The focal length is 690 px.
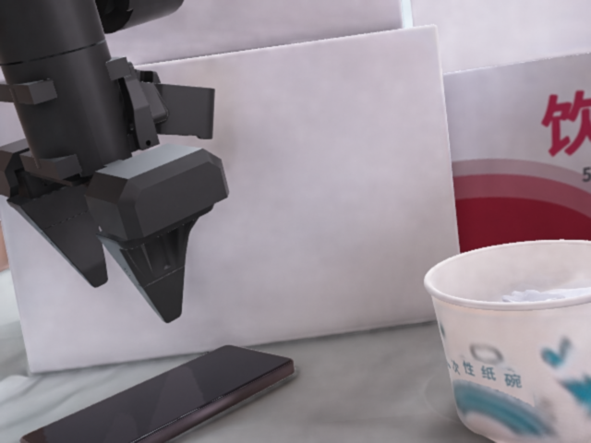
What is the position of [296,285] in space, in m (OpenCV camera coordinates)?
(0.001, 0.049, 0.527)

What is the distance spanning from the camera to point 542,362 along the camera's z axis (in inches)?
12.63

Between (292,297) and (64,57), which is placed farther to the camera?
(292,297)

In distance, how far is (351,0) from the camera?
1.663 feet

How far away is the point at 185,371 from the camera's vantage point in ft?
1.547

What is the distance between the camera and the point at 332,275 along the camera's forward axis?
20.71 inches

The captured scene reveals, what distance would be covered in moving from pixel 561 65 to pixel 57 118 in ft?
1.299

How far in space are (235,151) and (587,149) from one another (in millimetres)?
287

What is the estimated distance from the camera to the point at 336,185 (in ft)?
1.697

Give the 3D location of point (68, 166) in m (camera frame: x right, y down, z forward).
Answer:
(-0.120, -0.029, 0.366)

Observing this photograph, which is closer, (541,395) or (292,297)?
(541,395)

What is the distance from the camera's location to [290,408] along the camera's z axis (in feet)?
1.371

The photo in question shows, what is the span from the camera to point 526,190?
22.45 inches

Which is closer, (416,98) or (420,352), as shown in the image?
(420,352)

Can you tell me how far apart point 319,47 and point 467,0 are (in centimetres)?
20.3

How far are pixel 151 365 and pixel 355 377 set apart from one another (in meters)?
0.166

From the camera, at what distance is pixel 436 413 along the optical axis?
38.6 cm
